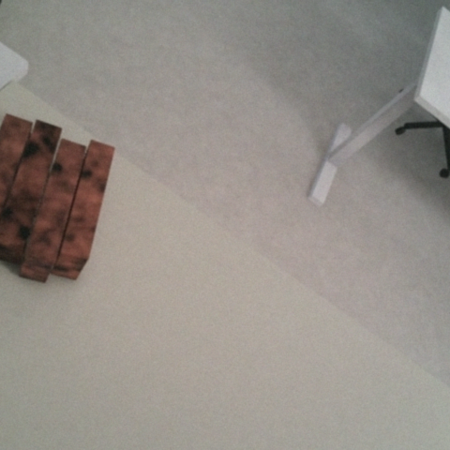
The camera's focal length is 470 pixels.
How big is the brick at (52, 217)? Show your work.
Physical size ≈ 24.9 cm
Edge pixels: (33, 280), (76, 142)
Size in the image = √((76 - 33)² + (280 - 142)²) = 145 px
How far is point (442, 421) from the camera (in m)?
1.034
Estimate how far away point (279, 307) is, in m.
0.987
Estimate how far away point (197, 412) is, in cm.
81.9
